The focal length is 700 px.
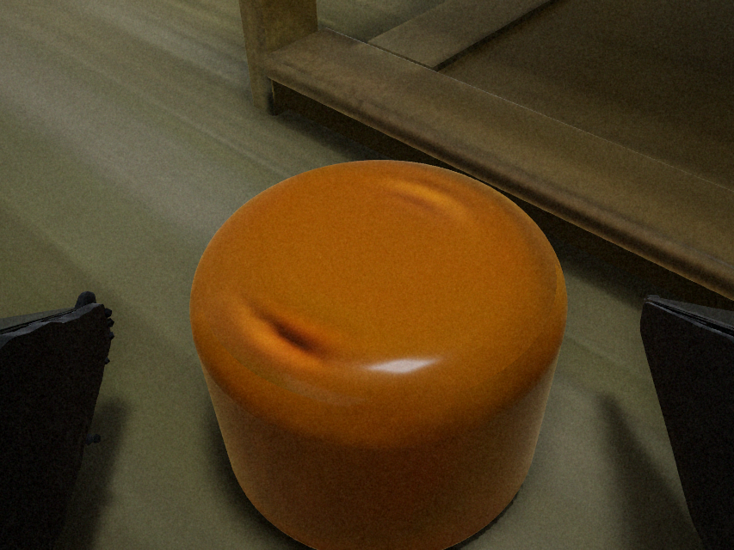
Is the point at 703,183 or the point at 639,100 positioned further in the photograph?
the point at 639,100

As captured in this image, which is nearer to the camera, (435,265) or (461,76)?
(435,265)

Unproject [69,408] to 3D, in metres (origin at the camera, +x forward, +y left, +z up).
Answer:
(0.092, 0.039, -0.018)

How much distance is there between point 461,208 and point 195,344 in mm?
40

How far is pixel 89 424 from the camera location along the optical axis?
99mm

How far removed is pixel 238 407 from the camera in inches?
3.32

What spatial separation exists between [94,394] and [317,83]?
0.097 metres

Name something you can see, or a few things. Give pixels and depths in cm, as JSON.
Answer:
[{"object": "orange cylinder", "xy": [317, 514], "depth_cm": 9.2}]

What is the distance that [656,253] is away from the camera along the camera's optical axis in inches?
4.93

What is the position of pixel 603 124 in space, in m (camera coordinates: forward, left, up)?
(0.154, -0.053, 0.034)

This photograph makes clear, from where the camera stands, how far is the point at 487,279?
0.087 metres

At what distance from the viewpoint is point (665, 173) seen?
13.7cm

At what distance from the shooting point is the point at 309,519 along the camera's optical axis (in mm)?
95

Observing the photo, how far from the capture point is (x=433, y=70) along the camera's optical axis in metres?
0.171

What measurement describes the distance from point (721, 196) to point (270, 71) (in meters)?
0.110

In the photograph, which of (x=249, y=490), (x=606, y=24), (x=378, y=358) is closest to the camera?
(x=378, y=358)

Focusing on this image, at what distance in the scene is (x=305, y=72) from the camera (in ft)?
0.562

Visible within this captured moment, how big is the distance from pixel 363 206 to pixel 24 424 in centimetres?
5.0
